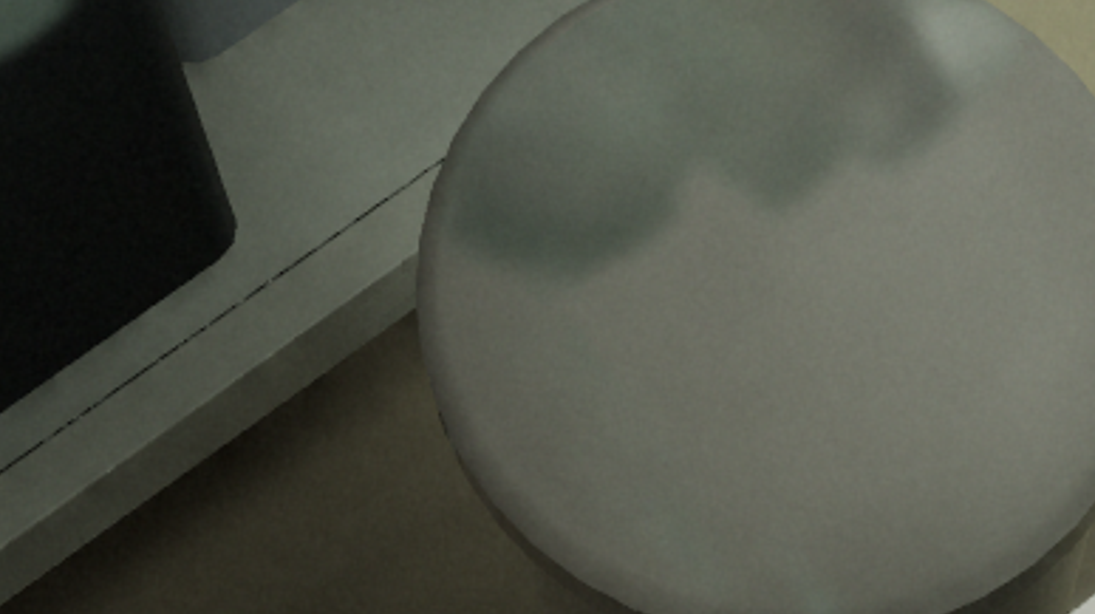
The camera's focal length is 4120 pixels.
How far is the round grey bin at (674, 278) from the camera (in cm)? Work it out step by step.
Physical span: about 24.8 cm
Edges: (418, 323), (1086, 545)
Span in the image = sqrt((1086 - 418)^2 + (545 - 323)^2) = 704 px
Depth = focal length * physical span / span in the image = 4120 * 24.8 / 704 = 145.1 cm
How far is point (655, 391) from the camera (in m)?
1.44
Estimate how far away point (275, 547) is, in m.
2.11
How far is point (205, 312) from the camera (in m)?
1.99
